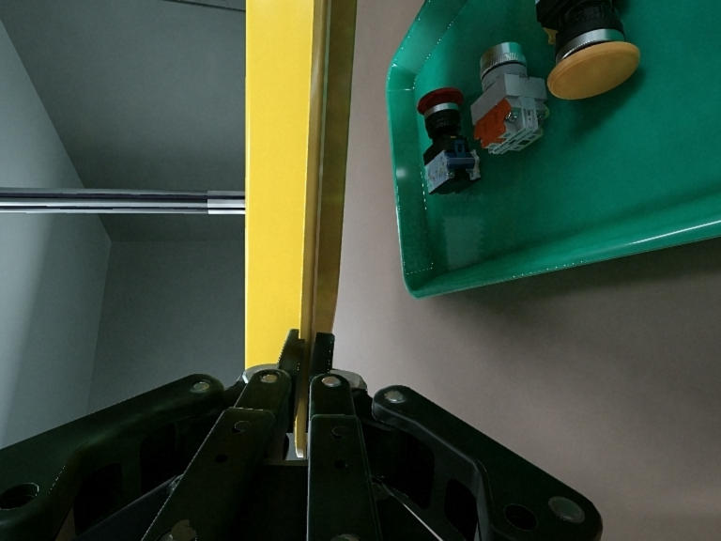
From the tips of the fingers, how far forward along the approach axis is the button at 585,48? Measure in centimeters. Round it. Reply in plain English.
Something like 5 centimetres.

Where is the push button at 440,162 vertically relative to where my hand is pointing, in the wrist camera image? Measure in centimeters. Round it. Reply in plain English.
Target offset 8 centimetres up.

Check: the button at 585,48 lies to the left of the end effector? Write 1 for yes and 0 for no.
0

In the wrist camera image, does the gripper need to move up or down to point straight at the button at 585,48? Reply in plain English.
Shift up.

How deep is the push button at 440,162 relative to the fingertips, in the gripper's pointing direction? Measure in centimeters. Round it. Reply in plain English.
Around 18 centimetres forward.

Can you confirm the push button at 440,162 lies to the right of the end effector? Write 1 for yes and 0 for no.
1

